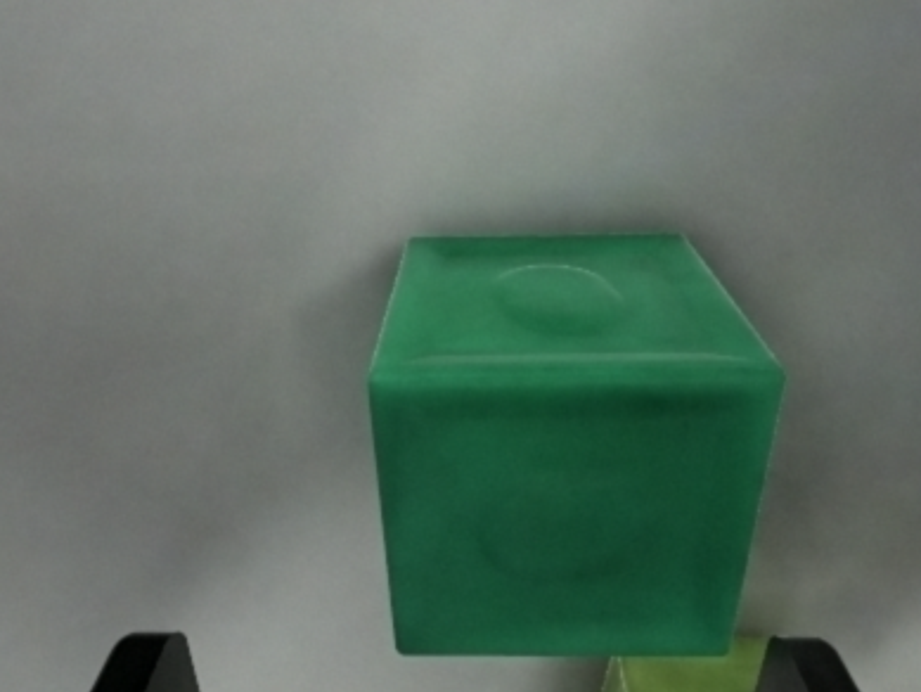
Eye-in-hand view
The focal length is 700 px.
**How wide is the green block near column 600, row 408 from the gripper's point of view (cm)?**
Around 5 centimetres, I'd say.

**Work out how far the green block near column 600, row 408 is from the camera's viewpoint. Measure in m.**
It's 0.09 metres away.

